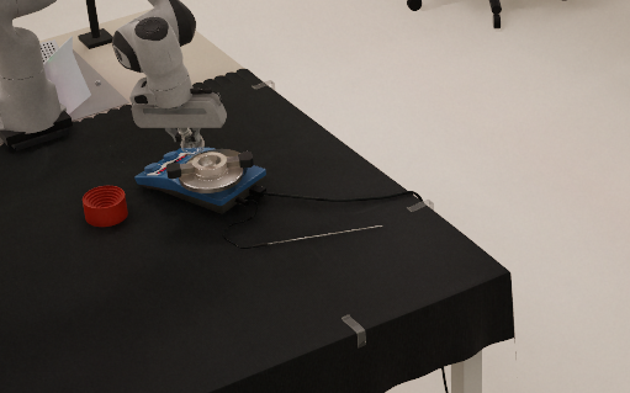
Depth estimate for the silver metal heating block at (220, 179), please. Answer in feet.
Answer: 10.1 ft
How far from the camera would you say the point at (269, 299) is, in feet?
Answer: 9.3 ft
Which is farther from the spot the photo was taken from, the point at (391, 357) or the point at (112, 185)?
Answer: the point at (112, 185)
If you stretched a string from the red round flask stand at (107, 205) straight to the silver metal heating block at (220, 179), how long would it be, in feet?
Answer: 0.9 ft
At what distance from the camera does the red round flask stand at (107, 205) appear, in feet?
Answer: 10.3 ft
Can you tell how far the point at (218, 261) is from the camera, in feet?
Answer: 9.7 ft
